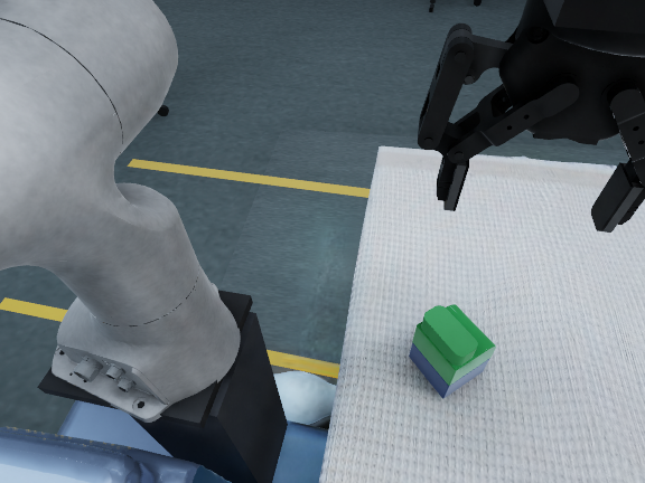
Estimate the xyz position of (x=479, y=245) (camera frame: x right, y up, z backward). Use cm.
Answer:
(23.7, -0.6, -63.7)

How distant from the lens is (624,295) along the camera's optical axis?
56.9cm

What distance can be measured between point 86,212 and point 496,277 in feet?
1.694

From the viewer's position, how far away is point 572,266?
0.604 metres

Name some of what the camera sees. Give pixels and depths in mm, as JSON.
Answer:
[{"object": "dark blue box", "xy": [413, 351], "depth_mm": 502}, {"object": "green block", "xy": [440, 342], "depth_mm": 437}]

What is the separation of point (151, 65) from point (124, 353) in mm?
277

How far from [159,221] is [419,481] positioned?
357 mm

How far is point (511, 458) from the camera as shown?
1.450ft

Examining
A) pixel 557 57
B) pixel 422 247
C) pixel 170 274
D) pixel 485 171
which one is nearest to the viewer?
pixel 557 57

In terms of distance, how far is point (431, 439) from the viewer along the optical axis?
457 mm

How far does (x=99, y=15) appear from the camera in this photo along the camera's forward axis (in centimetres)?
27.7

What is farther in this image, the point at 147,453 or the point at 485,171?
the point at 485,171

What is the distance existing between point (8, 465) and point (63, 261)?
290mm

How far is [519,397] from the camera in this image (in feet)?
1.588

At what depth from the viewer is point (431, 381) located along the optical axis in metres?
0.493

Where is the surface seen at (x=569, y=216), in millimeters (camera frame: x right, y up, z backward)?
(392, 40, -670)

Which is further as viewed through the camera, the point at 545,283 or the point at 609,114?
the point at 545,283

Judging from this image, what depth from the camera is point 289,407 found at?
42.58 inches
